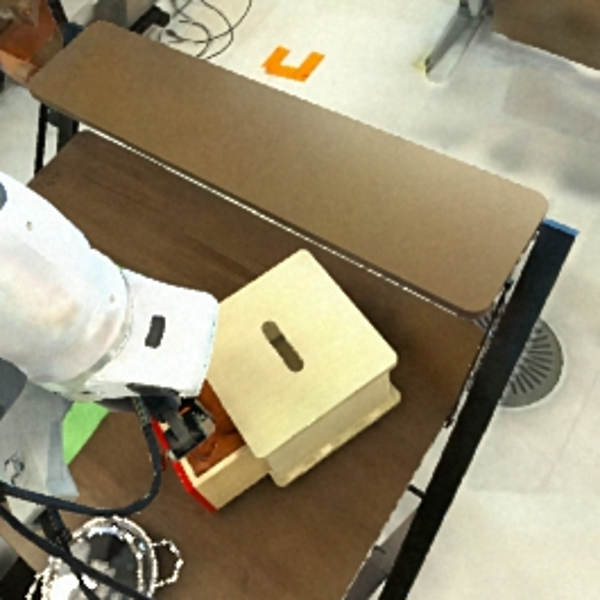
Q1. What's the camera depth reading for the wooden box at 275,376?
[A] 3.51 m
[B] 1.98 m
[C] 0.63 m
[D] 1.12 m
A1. [C] 0.63 m

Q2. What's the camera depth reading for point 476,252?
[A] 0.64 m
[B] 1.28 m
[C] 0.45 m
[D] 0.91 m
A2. [A] 0.64 m

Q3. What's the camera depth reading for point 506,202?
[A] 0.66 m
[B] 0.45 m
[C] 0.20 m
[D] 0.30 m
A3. [A] 0.66 m

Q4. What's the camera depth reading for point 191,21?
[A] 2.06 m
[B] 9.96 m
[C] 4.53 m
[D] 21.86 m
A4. [A] 2.06 m

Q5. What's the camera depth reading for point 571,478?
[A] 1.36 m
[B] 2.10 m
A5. [A] 1.36 m

